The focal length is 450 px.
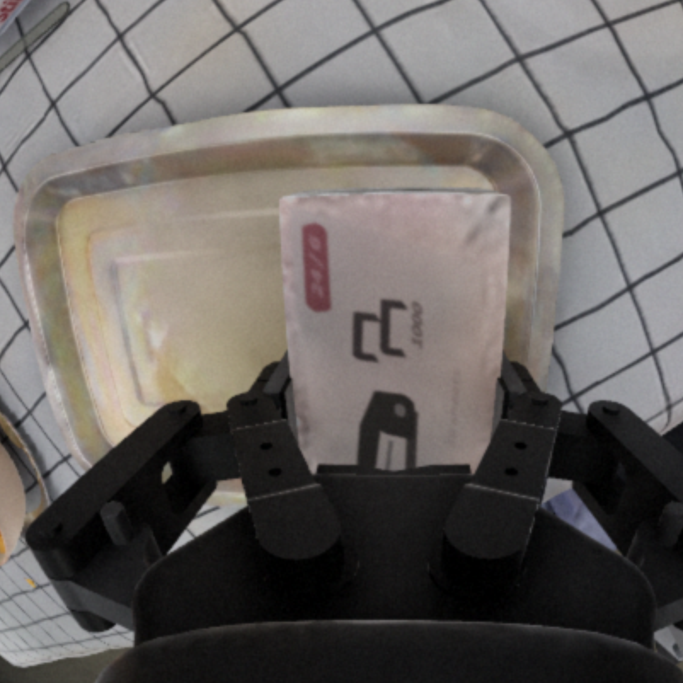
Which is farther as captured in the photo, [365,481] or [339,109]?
[339,109]

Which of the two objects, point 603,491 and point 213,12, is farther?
point 213,12

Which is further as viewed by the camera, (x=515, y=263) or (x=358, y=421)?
(x=515, y=263)

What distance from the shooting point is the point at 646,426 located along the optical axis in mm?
88

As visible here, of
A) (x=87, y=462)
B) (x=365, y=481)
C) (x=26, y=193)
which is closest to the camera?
(x=365, y=481)

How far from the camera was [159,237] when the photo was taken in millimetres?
194

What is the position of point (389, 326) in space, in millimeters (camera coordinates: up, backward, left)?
(4, -121, -13)

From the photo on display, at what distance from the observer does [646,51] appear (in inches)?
5.48

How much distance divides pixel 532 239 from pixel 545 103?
0.061 m

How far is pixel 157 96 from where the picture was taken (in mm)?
175

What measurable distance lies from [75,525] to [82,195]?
0.583ft

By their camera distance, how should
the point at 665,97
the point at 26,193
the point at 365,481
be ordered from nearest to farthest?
the point at 365,481
the point at 665,97
the point at 26,193

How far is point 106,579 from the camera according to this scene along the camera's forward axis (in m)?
0.066

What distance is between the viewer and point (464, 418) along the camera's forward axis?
0.127 m

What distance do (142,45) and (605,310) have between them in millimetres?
251

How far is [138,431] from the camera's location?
0.101m

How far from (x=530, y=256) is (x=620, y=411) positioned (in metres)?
0.086

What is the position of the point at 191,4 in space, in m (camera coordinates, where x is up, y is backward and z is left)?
(0.150, -0.157, 0.073)

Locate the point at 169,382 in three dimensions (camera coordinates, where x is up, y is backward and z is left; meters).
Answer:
(-0.020, -0.220, 0.089)

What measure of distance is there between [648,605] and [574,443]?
5.5cm

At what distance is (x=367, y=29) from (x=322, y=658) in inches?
7.86

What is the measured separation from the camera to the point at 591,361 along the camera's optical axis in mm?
194

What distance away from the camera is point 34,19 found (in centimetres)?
16.2
